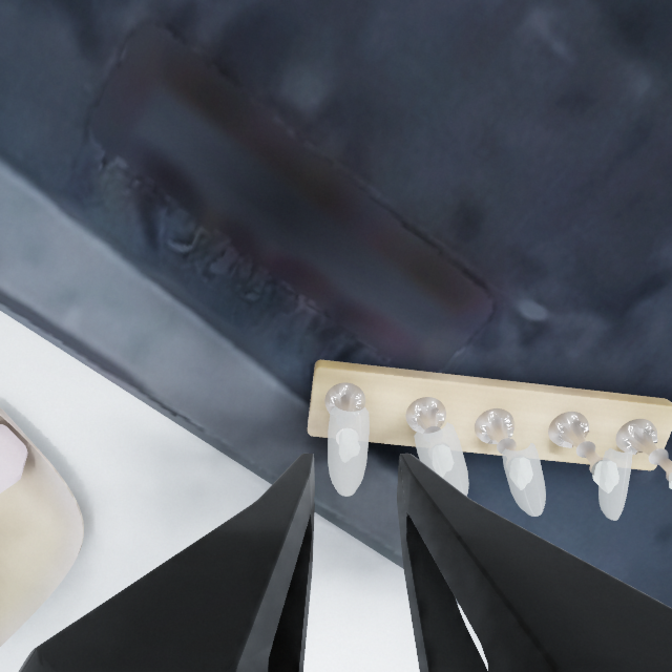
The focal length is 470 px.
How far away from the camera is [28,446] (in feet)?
0.506

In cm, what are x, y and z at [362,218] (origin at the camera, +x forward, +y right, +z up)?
(13.3, 0.8, 3.3)

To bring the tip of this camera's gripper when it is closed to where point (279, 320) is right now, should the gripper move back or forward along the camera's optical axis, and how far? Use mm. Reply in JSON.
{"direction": "forward", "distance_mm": 27}

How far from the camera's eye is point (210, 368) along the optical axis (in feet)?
0.488

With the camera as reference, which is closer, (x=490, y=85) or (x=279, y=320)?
(x=490, y=85)

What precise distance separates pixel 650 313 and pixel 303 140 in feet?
0.377

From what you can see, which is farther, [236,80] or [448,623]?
[236,80]

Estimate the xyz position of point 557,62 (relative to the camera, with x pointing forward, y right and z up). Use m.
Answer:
(0.119, 0.056, 0.069)

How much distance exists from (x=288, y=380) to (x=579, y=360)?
0.092m

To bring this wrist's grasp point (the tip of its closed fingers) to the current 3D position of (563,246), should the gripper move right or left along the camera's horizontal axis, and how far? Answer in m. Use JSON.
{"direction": "right", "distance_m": 0.060}

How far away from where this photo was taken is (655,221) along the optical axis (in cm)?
13.4

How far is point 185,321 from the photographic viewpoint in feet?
0.470

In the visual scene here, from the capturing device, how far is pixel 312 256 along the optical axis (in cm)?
13.6

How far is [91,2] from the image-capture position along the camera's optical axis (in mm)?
114

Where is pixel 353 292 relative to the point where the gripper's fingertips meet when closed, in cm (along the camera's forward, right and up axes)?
(2.4, 0.0, 4.7)

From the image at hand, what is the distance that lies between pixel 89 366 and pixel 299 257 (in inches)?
2.96

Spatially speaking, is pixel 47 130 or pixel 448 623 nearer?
pixel 448 623

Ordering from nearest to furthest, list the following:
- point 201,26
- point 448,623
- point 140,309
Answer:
point 448,623 < point 201,26 < point 140,309

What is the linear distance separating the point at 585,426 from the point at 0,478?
0.578ft

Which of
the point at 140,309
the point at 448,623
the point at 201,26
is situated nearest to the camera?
the point at 448,623

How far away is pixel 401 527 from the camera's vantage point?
0.109 meters

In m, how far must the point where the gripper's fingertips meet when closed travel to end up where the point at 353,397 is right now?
0.029

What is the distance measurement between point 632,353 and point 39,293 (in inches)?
7.16

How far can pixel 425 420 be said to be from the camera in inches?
5.46

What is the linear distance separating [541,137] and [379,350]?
0.242 ft

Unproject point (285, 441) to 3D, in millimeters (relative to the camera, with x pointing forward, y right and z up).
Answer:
(159, -17, -35)

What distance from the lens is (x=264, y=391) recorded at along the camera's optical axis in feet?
0.498
